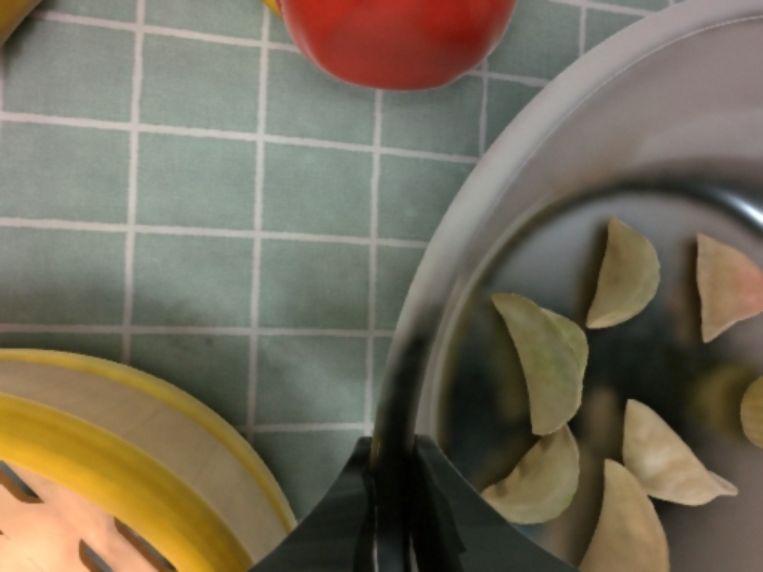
For the TCP to aim directly at the green dumpling @ (544, 364), the required in-plane correction is six centimetres right and one centimetre up.
The gripper's remaining advance to be level with the white dumpling @ (656, 444) is four centimetres.
I need to move sideways to line up with the dumpling @ (719, 273), and the move is fifteen centimetres right.
The distance from the camera to the green dumpling @ (544, 364) is fifteen centimetres.
